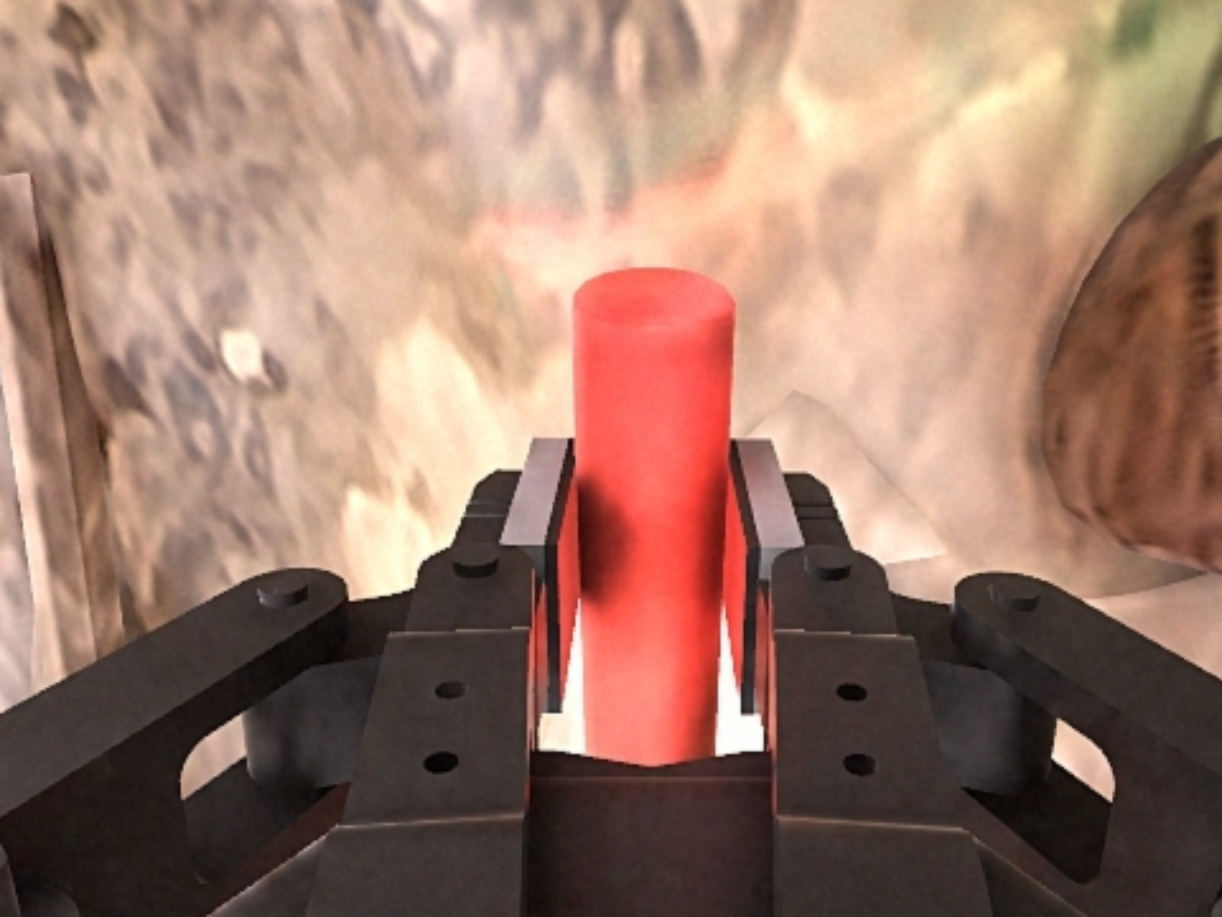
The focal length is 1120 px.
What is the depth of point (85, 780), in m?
0.09
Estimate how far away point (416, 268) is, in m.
0.49
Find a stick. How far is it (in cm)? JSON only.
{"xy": [75, 612], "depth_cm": 59.4}
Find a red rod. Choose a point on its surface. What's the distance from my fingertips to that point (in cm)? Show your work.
Where the fingertips would meet: pixel (652, 520), depth ≈ 15.7 cm
Red rod: pixel (663, 696), depth ≈ 15.7 cm
Forward = object depth − fingertip depth = 15.7 − 15.7 = 0.0 cm
Right of the fingertips ≈ 0.1 cm
Down from the fingertips ≈ 2.5 cm
Total distance = √(forward² + right² + down²) = √(0.0² + 0.1² + 2.5²) = 2.5 cm
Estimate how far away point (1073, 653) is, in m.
0.10
